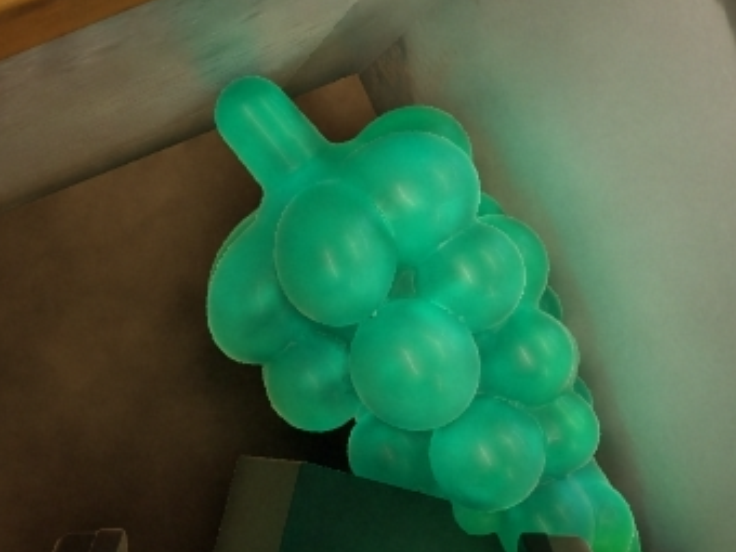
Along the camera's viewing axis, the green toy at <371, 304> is 14.4 centimeters out.
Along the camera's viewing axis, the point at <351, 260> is 14.0 centimeters out.
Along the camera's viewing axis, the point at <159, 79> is 13.3 centimeters out.
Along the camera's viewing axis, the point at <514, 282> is 14.8 centimeters out.
